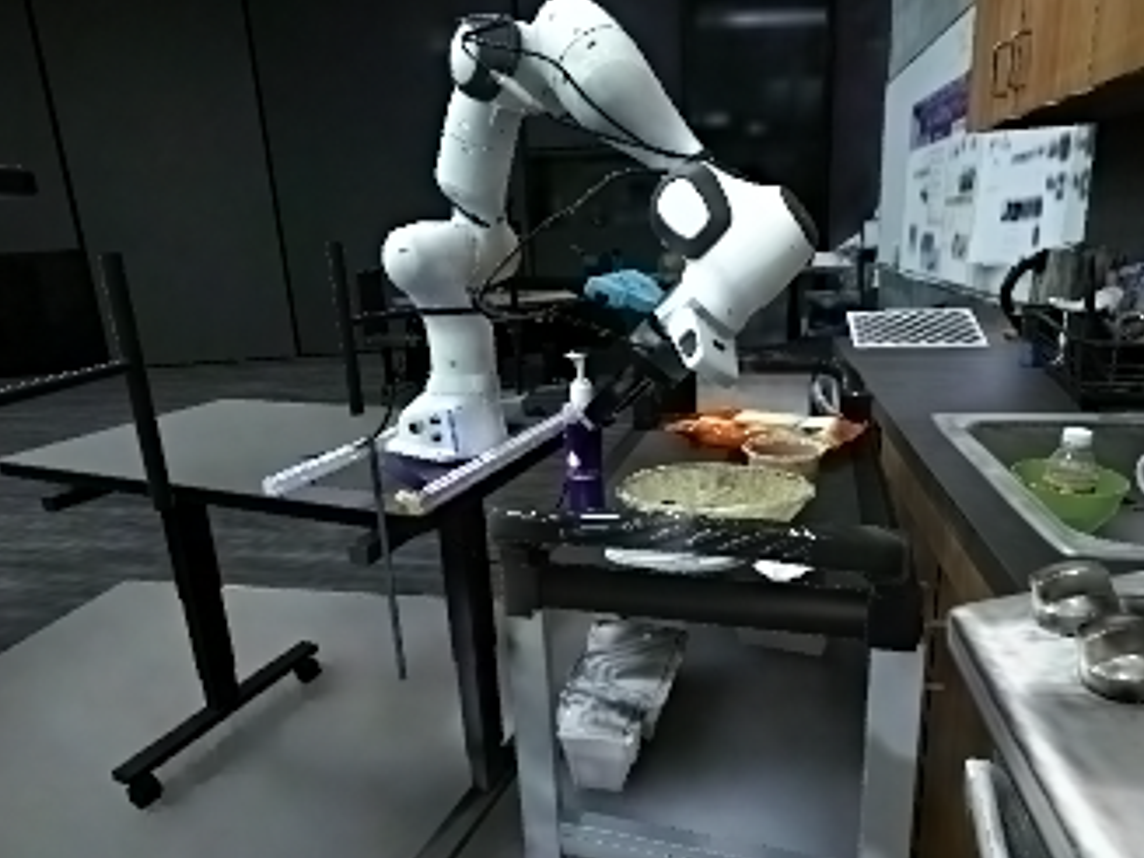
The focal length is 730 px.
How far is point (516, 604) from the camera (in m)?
0.81
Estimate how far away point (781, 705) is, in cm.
109.7
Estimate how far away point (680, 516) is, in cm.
64.2
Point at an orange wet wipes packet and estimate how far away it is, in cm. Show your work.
Position in the image: (820, 429)
Endpoints: (678, 423), (849, 440)
Size in pixels = √((849 - 678)² + (440 - 423)²) = 172 px
Actual size ≈ 27.1 cm
Depth = focal length × actual size / size in pixels = 730 × 27.1 / 172 = 115.0 cm
